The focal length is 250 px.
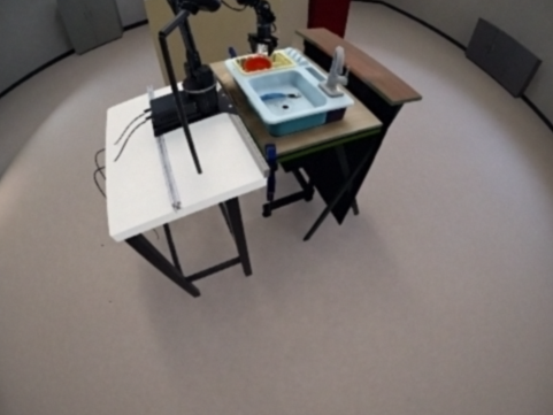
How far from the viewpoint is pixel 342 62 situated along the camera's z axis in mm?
525

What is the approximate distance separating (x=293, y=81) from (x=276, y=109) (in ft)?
0.48

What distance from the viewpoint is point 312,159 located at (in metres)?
1.14

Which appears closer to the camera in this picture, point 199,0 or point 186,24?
point 199,0

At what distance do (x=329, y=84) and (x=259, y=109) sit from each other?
22.5 centimetres

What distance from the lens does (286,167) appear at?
1.11 m

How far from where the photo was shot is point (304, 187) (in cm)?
140.3

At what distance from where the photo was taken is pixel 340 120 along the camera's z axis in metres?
0.70

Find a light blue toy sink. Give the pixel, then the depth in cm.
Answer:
(286,120), 59.0 cm

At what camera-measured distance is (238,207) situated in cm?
67.2

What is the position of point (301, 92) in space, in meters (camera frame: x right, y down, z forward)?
(0.081, -0.364, 0.745)

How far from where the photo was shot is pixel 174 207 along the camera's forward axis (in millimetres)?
541

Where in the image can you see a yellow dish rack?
(281, 61)

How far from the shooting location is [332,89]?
65.4 cm

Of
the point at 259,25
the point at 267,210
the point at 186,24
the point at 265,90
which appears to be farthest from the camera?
the point at 267,210

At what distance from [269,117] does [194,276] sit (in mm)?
703

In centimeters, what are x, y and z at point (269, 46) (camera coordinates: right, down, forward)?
(-1.9, -49.7, 67.4)

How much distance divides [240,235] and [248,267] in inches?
13.73

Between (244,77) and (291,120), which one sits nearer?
(291,120)
